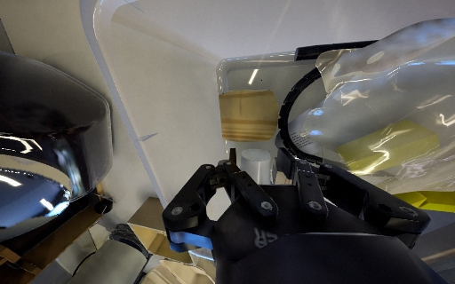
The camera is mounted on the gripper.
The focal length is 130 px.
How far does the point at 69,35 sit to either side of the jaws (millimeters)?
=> It's 246 mm left.
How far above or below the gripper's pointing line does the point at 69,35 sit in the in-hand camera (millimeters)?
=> Shift 145 mm up to line up.
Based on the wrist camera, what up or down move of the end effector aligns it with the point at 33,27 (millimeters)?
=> Nudge it 158 mm up.
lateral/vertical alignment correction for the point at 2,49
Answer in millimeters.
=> Correction is 376 mm left and 136 mm up.
